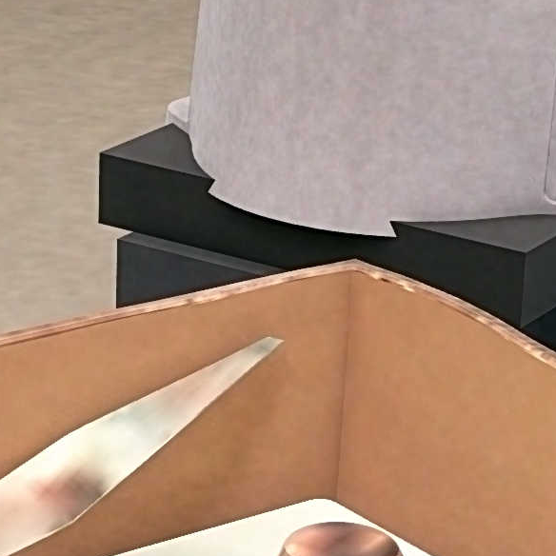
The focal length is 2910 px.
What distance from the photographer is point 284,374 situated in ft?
1.78

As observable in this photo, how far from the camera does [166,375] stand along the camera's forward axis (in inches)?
20.68

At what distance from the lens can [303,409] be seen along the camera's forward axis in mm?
548

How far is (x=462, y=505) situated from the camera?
0.53m

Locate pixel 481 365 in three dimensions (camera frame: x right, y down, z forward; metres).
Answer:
(0.036, 0.016, 0.521)

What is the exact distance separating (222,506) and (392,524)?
0.03m

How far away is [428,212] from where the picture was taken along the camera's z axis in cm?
97.5

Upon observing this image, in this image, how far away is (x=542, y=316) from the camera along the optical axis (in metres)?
1.01

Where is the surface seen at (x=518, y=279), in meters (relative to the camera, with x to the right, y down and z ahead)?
(0.079, 0.001, 0.953)

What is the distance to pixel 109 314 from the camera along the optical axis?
0.52 meters

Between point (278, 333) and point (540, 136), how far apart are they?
0.45 m

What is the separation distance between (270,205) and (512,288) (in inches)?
3.54

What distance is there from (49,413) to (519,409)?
0.271ft

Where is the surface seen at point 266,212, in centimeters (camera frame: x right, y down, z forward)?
(-0.4, -2.2, 98.8)

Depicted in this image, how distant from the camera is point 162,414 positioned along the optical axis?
51.5 centimetres

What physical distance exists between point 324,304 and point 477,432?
40 mm

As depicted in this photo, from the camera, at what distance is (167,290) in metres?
1.02
